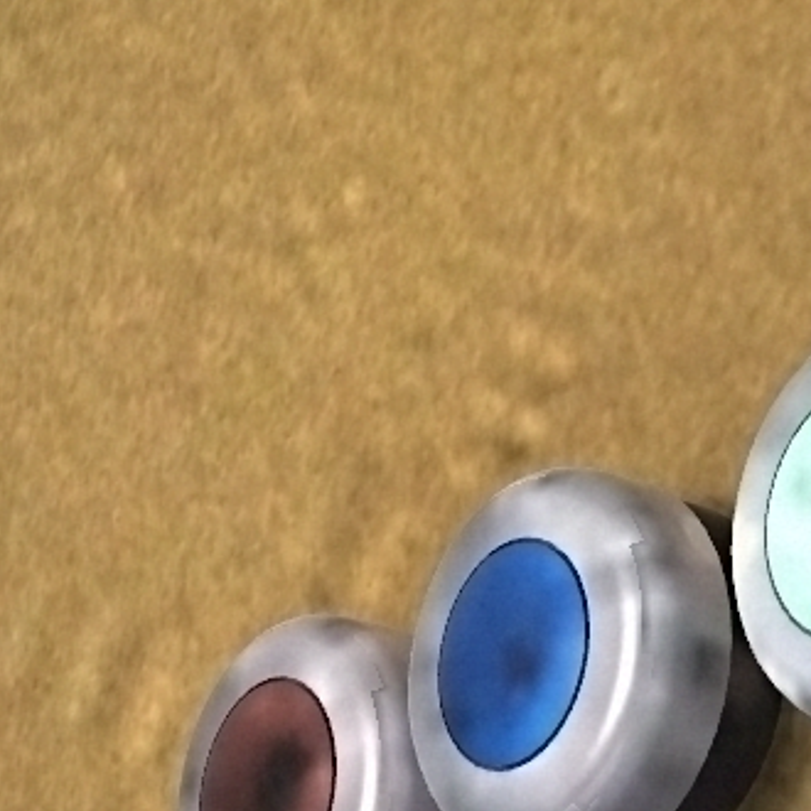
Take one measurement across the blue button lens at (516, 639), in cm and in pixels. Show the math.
Actual span: about 4.1 cm
Edges: (492, 766), (536, 543)
Span in the image = sqrt((536 - 492)^2 + (766 - 543)^2) = 227 px
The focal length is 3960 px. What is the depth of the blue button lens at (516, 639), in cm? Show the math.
Depth = focal length * actual span / span in the image = 3960 * 4.1 / 227 = 71.5 cm
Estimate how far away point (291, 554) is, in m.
0.846
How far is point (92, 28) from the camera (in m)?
0.953
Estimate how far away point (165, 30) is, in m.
0.927
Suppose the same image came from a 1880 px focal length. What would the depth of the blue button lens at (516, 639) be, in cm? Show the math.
Depth = focal length * actual span / span in the image = 1880 * 4.1 / 227 = 34.0 cm
